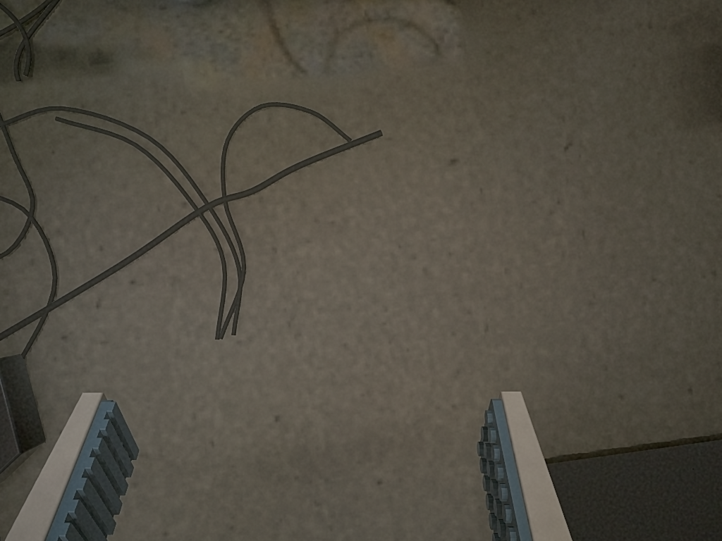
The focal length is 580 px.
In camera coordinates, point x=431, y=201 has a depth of 0.727 metres.
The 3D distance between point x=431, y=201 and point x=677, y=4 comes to 0.414 metres.
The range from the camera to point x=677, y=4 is 0.753 metres.
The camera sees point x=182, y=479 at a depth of 0.698 metres.
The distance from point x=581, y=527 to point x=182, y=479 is 0.453 metres.
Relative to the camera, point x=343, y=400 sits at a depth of 0.712 metres.
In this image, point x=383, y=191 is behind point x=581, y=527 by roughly 0.228 metres.
